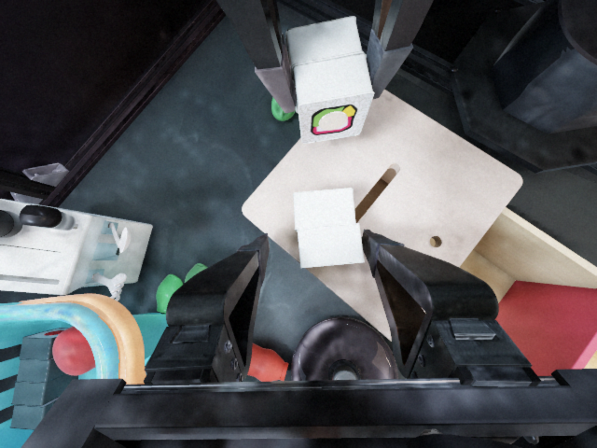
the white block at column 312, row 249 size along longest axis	0.035 meters
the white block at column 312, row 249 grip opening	0.021 meters
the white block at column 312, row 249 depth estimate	0.126 meters
